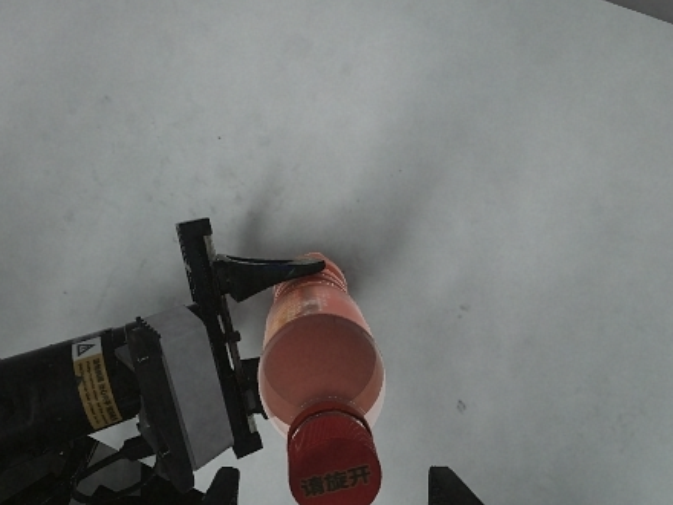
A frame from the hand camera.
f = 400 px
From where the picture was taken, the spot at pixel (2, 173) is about 0.374 m away.
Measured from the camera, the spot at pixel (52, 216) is 0.371 m away.
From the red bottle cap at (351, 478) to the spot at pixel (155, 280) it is 0.303 m.
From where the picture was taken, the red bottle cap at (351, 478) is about 0.127 m away.
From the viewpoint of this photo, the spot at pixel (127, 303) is 0.364 m away.
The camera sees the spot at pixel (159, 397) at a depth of 0.163 m.
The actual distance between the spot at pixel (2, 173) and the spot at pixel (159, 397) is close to 0.362 m.
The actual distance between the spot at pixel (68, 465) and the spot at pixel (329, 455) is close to 1.085 m.
